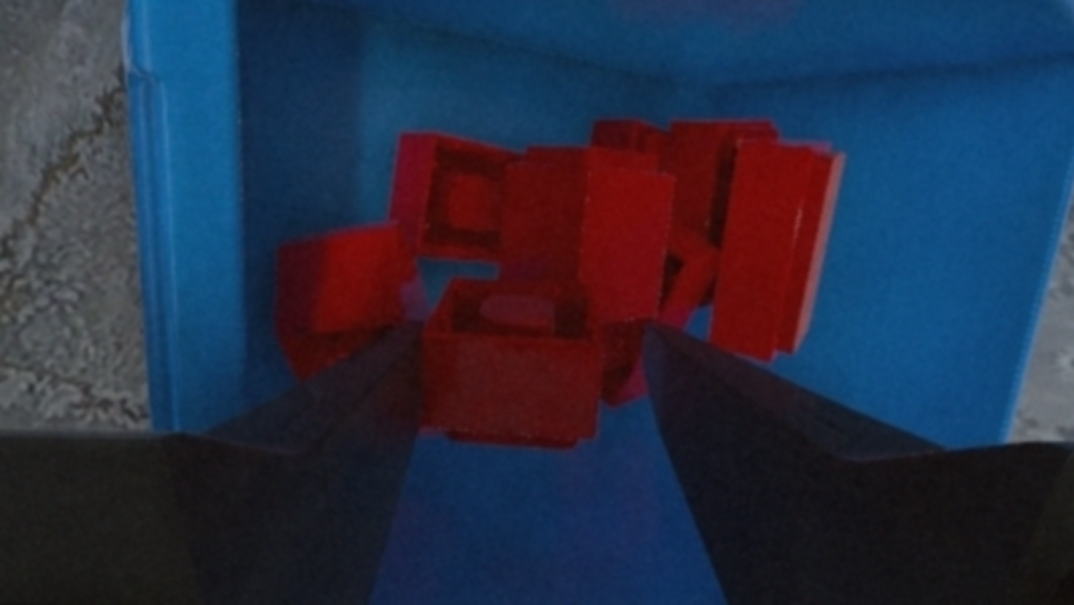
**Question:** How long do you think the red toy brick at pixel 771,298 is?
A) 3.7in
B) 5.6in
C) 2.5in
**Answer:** C

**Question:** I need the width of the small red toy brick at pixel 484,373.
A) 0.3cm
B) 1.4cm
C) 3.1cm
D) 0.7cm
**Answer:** C

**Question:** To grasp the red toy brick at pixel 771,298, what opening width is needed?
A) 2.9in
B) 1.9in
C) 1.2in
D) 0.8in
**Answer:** C

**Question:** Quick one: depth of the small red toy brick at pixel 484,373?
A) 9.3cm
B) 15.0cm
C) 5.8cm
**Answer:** A

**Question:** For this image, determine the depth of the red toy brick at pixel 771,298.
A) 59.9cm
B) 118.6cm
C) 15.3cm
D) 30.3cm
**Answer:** C

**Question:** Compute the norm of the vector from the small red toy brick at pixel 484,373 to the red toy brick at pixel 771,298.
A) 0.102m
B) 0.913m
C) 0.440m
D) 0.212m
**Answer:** A

